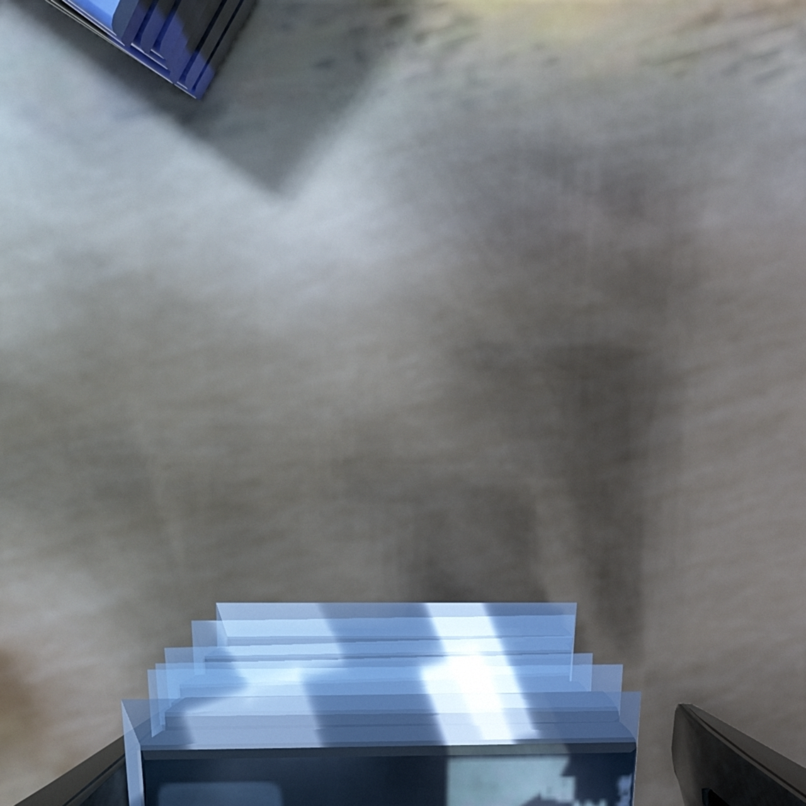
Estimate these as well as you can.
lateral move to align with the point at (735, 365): Right by 6.7 centimetres.
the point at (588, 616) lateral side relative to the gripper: Right.
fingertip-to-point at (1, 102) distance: 14.7 centimetres.
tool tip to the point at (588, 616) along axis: 1.5 centimetres.
